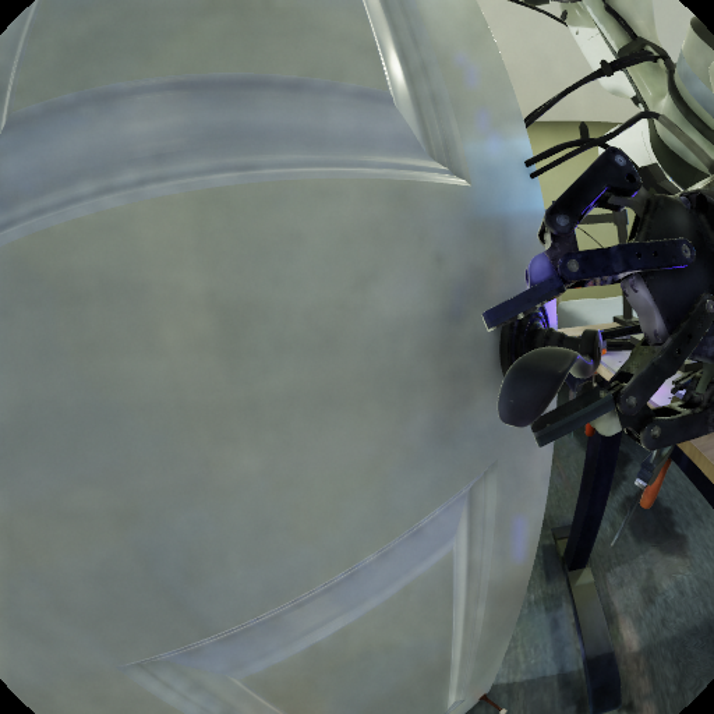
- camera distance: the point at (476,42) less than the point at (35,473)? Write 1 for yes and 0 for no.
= 0
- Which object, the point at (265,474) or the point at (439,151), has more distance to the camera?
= point at (439,151)
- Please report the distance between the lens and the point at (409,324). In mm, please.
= 142
